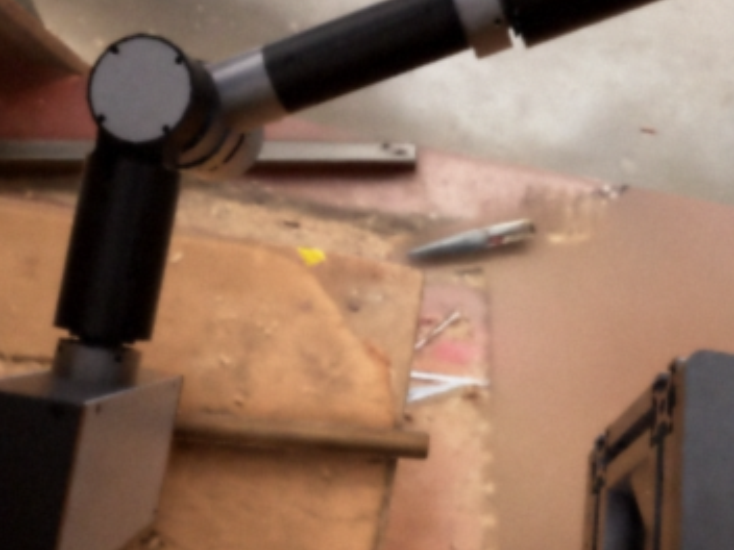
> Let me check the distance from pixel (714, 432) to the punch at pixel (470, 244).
460 mm
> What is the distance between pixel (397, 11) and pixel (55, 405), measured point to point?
226 mm
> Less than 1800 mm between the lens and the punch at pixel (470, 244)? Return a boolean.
True
